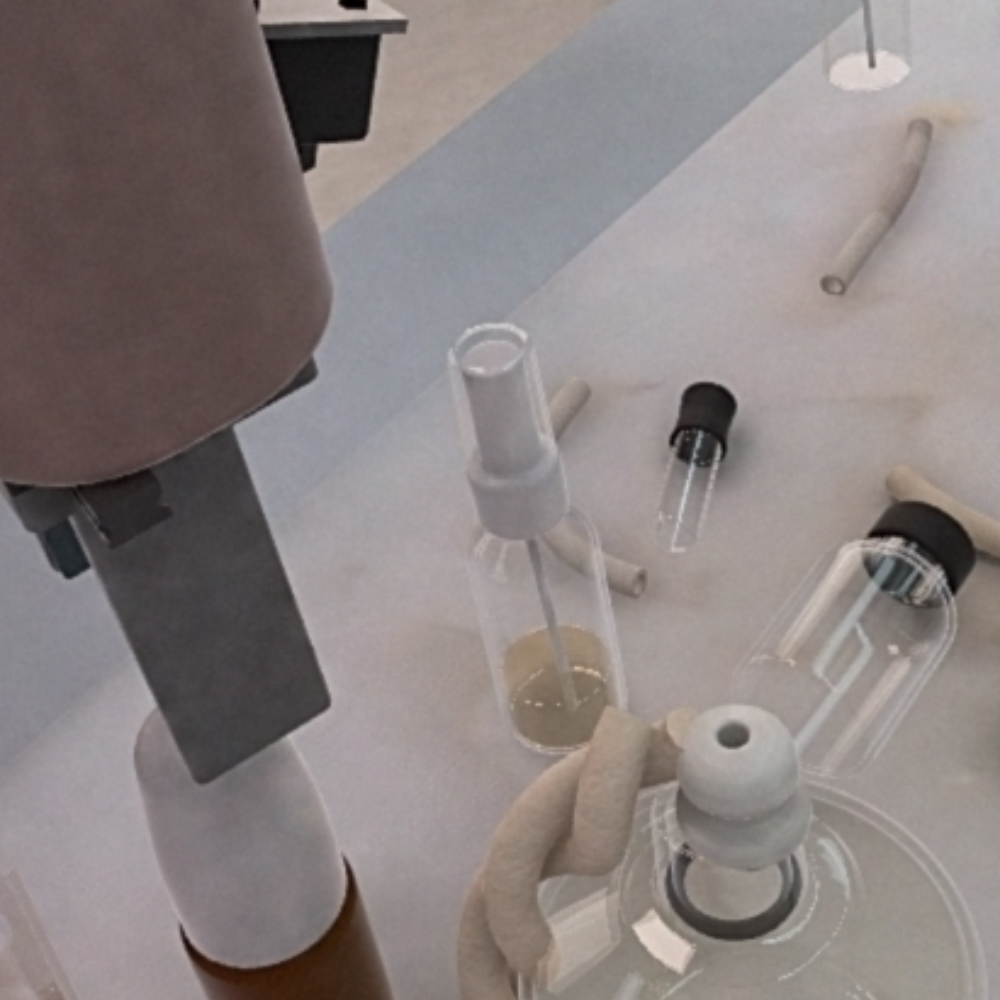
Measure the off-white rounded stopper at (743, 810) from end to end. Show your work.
Physical span ≈ 2.5 cm
Edge pixels: (743, 705), (743, 870)
Span in the image = 870 - 705 = 165 px
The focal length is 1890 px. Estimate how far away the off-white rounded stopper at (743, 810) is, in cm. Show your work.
Depth = focal length * physical span / span in the image = 1890 * 2.5 / 165 = 28.6 cm
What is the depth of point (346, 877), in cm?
32.7
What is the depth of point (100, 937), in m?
0.402
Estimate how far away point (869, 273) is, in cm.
53.8
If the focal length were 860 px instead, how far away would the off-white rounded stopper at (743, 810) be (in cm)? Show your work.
Depth = focal length * physical span / span in the image = 860 * 2.5 / 165 = 13.0 cm
